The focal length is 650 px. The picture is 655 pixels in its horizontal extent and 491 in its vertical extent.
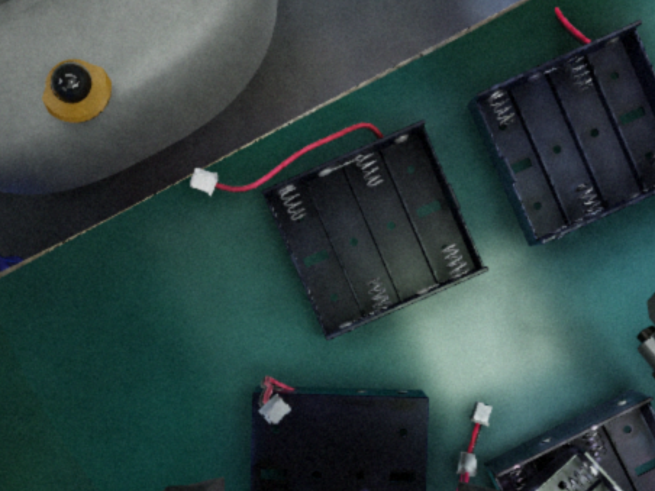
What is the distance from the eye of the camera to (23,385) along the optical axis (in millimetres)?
241

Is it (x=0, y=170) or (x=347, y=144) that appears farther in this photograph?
(x=0, y=170)

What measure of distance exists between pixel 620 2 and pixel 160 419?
0.233 metres

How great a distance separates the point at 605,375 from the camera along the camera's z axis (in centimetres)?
24.2

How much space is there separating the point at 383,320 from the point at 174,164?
789 millimetres

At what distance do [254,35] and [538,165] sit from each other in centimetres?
60.3

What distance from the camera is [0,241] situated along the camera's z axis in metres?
0.969

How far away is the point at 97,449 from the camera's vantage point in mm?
240

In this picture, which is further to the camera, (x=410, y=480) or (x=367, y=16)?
(x=367, y=16)

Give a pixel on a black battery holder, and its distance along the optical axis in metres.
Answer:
(322, 416), 0.225 metres

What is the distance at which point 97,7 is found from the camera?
696 millimetres

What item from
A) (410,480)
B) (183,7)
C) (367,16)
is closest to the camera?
(410,480)

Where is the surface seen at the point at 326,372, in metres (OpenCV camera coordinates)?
(0.000, 0.049, 0.242)

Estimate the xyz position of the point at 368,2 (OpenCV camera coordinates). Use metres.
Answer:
(0.061, -0.357, 0.992)

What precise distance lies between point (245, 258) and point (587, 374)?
0.137 m

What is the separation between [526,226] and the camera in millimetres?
238

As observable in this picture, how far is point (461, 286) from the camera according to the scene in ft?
0.801

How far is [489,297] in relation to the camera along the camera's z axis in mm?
244
